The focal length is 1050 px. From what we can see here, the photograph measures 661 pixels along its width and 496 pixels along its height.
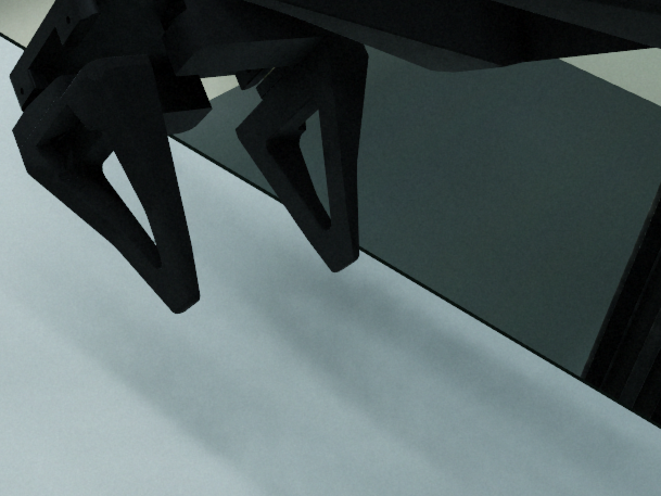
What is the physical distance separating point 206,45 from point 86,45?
0.045m

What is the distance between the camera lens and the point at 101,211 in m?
0.346

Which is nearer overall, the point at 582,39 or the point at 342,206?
the point at 582,39

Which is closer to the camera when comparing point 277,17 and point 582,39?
point 582,39

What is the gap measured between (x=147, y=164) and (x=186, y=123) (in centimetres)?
7.9

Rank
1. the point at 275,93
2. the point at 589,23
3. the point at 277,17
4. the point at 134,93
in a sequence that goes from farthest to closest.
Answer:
the point at 275,93, the point at 277,17, the point at 134,93, the point at 589,23

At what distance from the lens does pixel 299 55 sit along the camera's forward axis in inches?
14.79

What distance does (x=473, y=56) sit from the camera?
17.9 centimetres

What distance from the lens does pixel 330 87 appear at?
36.8 centimetres

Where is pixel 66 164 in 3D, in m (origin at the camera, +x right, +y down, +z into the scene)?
(-0.087, -0.028, 0.349)

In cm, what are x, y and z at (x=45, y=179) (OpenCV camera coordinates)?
(-9.6, -2.3, 35.4)

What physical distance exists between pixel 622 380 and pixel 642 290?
11.5 cm

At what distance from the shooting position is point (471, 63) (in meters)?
0.184

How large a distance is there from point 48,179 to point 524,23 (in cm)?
21.3

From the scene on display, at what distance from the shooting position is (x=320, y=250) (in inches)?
15.17

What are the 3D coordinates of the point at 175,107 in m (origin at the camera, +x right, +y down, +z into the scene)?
(-0.056, -0.051, 0.381)

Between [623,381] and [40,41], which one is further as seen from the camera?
[623,381]

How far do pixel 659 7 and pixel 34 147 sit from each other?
25.6 cm

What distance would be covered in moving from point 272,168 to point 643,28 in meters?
0.266

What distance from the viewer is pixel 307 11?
160mm

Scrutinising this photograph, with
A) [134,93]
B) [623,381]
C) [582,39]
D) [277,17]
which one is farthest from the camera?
[623,381]

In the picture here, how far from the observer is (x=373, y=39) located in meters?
0.175

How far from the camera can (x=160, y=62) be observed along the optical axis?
0.388 meters
